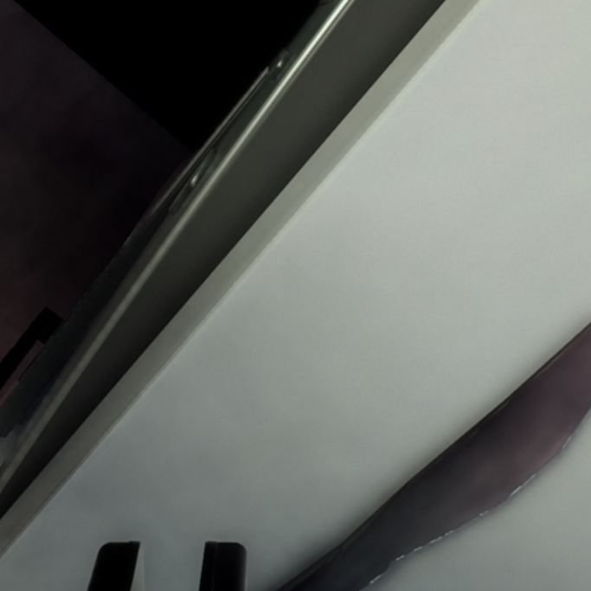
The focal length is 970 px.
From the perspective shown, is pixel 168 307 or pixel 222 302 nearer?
pixel 222 302

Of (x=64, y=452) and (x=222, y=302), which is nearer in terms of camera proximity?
(x=222, y=302)

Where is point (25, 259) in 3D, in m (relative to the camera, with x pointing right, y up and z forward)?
(-0.301, 0.041, 1.068)

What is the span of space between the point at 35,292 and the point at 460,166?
0.95m

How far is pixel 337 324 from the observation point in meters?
0.19

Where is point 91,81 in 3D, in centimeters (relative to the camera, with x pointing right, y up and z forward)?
(-21.8, 22.8, 101.9)

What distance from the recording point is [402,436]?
194mm

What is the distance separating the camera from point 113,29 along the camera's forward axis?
1.00 metres

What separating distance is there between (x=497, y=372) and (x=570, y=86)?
2.21 inches

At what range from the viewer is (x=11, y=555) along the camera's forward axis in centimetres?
19.9

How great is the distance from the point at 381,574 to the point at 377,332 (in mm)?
51

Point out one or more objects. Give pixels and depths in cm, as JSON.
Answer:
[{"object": "dark plastic knife", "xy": [545, 397], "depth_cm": 19.0}]

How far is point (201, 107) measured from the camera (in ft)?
3.35

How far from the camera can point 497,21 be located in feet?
0.57

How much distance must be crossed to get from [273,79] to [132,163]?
817mm

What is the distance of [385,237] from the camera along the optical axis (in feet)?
0.60

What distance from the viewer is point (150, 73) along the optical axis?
3.318 ft

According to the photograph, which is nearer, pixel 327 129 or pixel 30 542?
pixel 30 542
